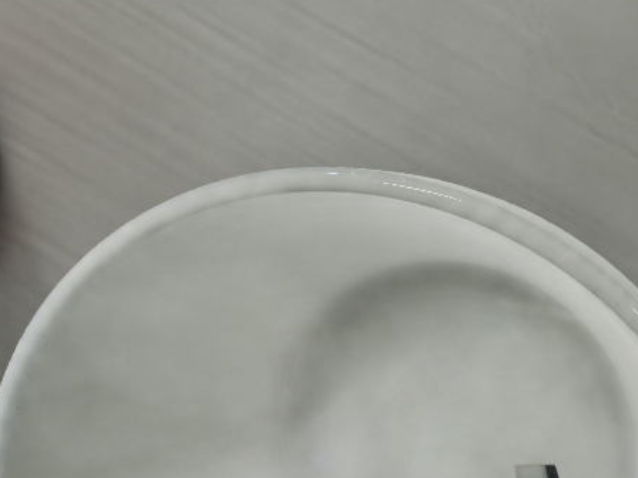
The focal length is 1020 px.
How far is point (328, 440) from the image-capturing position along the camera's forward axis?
0.234 metres

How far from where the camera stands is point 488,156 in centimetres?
21.5

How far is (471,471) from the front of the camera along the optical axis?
222 mm

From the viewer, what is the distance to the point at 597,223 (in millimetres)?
208

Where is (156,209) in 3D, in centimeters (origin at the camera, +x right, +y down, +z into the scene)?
(-2.4, -0.4, 16.0)

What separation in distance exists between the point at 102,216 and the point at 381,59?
3.13 inches

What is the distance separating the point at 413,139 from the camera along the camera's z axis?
22.1cm

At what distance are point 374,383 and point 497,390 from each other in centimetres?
2.8

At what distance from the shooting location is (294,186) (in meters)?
0.150

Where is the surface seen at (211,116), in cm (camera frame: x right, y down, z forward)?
(-2.3, -2.7, 23.8)

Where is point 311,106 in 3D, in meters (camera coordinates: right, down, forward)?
(-0.001, -0.029, 0.229)

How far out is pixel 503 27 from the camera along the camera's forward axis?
8.26 inches

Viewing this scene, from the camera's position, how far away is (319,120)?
22.9cm

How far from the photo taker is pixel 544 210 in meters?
0.212
